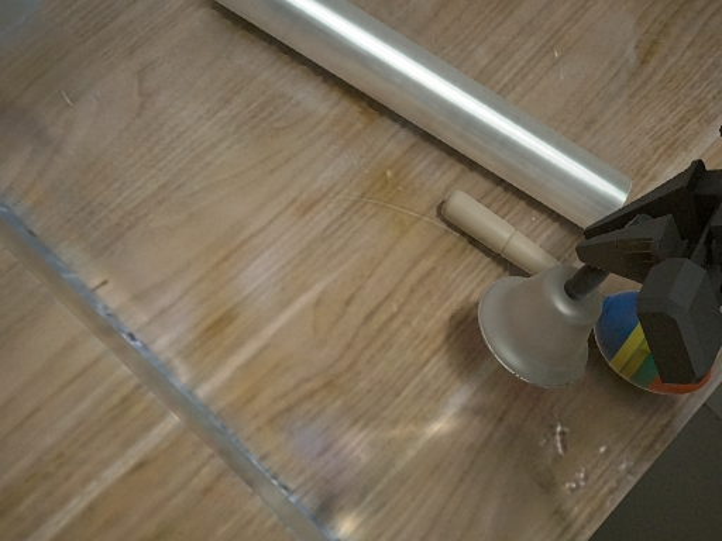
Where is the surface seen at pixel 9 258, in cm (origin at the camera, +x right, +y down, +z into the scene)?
(-19.6, -0.7, 160.2)

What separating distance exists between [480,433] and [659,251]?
0.190 metres

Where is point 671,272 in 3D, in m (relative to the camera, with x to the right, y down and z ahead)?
(0.167, 0.001, 1.548)

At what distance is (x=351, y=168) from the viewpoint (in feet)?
5.803

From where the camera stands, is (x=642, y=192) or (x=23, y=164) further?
(x=642, y=192)

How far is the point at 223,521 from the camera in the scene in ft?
5.175

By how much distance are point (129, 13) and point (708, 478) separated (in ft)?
4.704

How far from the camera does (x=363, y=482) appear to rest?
1.641 m

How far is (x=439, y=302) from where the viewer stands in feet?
5.724

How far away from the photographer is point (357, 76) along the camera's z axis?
178.3 cm

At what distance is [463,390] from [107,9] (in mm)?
315

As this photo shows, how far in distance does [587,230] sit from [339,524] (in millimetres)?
221

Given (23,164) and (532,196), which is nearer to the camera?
(23,164)

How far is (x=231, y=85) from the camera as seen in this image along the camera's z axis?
1.757 metres

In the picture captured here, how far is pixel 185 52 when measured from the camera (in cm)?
175.2

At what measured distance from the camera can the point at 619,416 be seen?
5.800 ft

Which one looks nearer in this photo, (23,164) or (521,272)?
(23,164)
